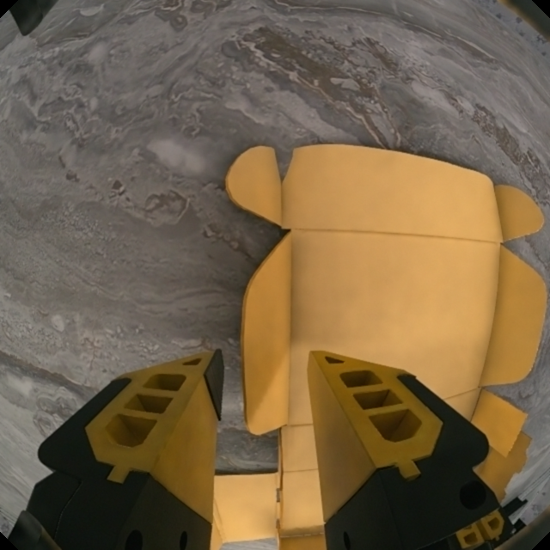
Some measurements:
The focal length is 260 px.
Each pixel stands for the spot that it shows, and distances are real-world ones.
| distance the spot at x=33, y=292 to the spot at x=388, y=153 | 20.8 cm |
| the spot at x=33, y=292 distance to camera | 10.7 cm |
| measured depth of the spot at x=118, y=276 | 11.1 cm |
